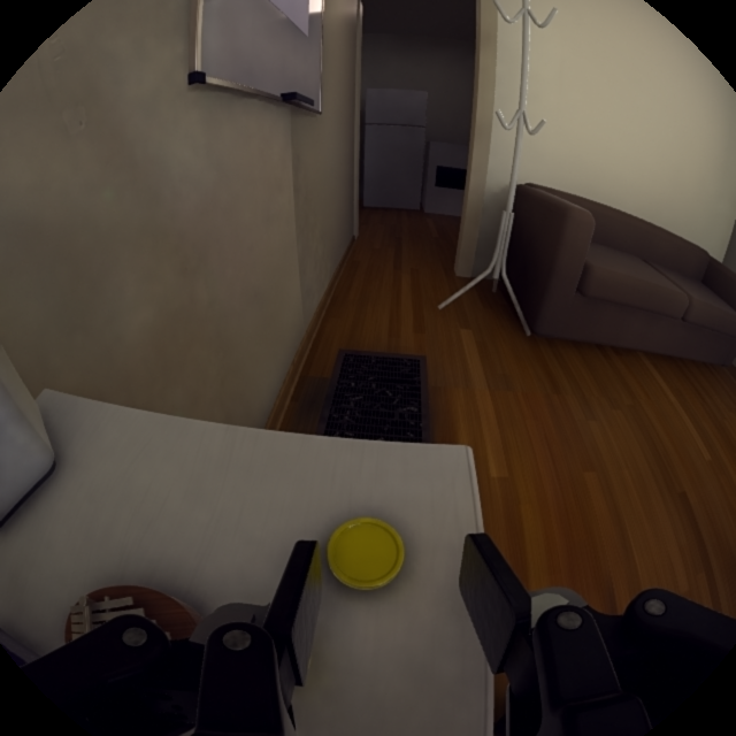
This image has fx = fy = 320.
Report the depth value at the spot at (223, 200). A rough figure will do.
0.54m
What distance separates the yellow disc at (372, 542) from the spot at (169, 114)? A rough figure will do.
0.58m
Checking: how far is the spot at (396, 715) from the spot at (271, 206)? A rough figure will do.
0.96m
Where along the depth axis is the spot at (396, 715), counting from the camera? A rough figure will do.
0.06m
